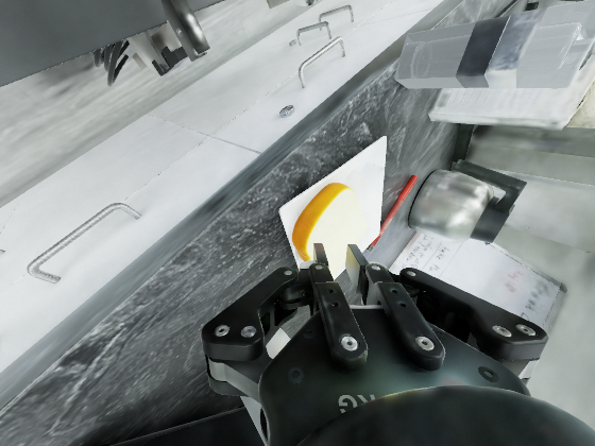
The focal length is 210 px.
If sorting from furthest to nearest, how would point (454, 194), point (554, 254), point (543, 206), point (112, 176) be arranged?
point (554, 254) → point (543, 206) → point (454, 194) → point (112, 176)

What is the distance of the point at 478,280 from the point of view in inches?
21.09

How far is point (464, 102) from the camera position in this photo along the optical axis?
0.323m

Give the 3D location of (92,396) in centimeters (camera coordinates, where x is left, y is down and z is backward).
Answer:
(16.5, 14.1, -17.0)

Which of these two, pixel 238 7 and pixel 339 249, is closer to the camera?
pixel 339 249

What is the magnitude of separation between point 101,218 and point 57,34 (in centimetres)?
15.6

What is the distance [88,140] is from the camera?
2.359 feet

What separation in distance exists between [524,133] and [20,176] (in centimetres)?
138.4

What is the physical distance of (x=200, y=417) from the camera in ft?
0.909

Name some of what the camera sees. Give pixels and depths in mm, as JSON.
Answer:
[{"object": "silver coffee pot", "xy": [465, 218], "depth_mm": 420}, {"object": "cabinet door", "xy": [357, 11], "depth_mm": 545}, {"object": "translucent grey container", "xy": [474, 51], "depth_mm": 202}, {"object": "cupboard door", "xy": [143, 154], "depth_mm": 418}]

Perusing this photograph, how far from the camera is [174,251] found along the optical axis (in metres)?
0.173

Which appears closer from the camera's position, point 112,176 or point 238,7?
point 112,176

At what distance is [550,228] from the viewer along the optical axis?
48.3 centimetres

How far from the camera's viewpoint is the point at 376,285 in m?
0.103

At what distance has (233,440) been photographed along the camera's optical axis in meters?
0.250

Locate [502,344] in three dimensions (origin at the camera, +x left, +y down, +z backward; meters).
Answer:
(-0.075, 0.045, -0.073)

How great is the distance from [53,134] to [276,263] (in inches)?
35.21

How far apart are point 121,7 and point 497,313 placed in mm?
328
